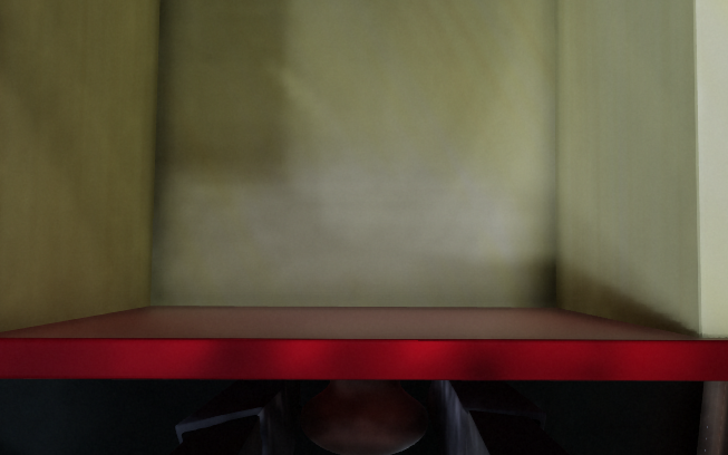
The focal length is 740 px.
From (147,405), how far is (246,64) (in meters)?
0.094

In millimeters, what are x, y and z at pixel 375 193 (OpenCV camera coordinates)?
(3, -9, 184)

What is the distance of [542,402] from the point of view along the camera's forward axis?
196 mm

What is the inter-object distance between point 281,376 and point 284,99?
3.99 inches

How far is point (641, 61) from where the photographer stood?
12.6 cm

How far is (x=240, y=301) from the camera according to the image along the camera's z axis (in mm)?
183

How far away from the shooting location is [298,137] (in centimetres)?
18.5

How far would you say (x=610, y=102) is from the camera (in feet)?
0.468

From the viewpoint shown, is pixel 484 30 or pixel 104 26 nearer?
pixel 104 26

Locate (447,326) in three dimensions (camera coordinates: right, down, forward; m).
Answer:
(0.014, 0.016, 0.123)

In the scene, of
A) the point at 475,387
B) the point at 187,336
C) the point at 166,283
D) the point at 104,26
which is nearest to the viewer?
the point at 187,336

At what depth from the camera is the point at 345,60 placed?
18.7 cm

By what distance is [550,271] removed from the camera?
0.183m

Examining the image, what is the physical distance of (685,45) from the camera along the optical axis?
0.109 meters

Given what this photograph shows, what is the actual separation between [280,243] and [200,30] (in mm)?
58

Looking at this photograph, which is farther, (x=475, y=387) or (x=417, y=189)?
(x=417, y=189)

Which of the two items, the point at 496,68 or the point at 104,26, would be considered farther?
the point at 496,68

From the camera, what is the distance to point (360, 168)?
18.5cm

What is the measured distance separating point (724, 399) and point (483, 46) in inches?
4.27

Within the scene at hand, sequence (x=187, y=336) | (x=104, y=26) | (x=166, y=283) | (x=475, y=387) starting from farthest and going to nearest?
1. (x=166, y=283)
2. (x=104, y=26)
3. (x=475, y=387)
4. (x=187, y=336)

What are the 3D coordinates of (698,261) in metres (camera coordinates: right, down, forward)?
(0.048, 0.005, 0.104)

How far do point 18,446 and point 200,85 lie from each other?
4.21 inches

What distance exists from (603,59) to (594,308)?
0.166ft
